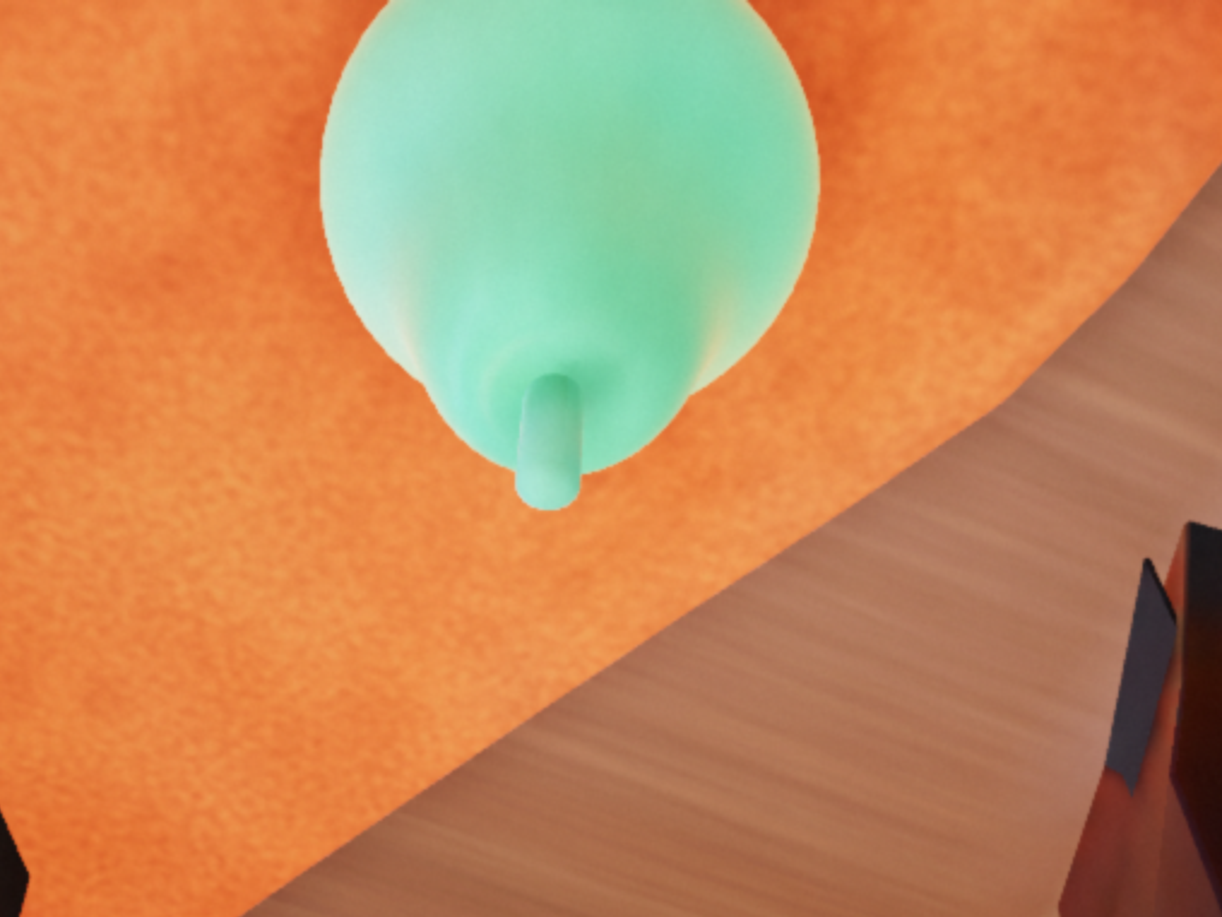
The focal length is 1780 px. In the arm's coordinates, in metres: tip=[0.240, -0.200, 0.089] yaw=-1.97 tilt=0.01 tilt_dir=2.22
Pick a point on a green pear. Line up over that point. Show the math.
Green pear: at (487, 135)
Going straight down, the gripper lands at: (560, 329)
Offset right in the picture ≈ -0.006 m
Offset up in the picture ≈ 0.006 m
Picture right, in the arm's axes = (cos(yaw), sin(yaw)) = (cos(-1.97), sin(-1.97)) = (-0.389, -0.921)
Picture up, in the arm's axes = (-sin(yaw), cos(yaw)) = (0.921, -0.389)
Move = offset right × picture right + offset up × picture up = -0.006 × (-0.389, -0.921) + 0.006 × (0.921, -0.389) = (0.008, 0.003) m
Goal = tip + move = (0.240, -0.200) + (0.008, 0.003) = (0.248, -0.197) m
Length of the move = √(0.008² + 0.003²) = 0.009 m
Already lined up (within 0.02 m)? 0.009 < 0.02, so yes
